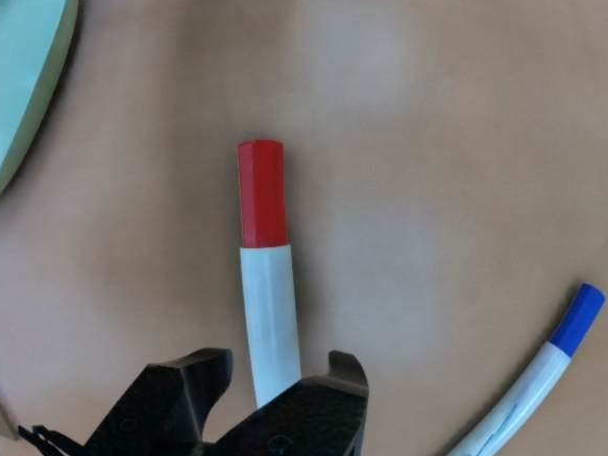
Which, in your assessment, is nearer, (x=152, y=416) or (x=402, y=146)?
(x=152, y=416)

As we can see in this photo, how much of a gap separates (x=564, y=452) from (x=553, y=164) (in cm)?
19.3

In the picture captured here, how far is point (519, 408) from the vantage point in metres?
0.095

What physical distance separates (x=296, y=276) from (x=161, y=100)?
90 millimetres

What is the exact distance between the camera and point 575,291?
10.6 centimetres

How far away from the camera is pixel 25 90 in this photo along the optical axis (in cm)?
10.8

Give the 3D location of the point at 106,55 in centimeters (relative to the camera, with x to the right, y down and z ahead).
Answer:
(-9.4, -8.2, 10.9)

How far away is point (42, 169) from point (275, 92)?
12.4 centimetres

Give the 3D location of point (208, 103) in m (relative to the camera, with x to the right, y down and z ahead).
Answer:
(-0.037, -0.048, 0.108)

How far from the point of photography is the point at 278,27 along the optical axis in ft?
0.345

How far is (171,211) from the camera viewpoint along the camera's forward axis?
0.111 meters

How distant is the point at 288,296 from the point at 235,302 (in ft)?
0.087

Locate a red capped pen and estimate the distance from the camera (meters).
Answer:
(267,266), 0.094 meters

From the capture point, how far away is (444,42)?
0.103 metres

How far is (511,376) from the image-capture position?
11.0cm

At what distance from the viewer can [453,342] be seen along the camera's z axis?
0.362ft

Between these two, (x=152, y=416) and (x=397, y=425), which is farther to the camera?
(x=397, y=425)

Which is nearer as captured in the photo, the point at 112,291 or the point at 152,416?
the point at 152,416
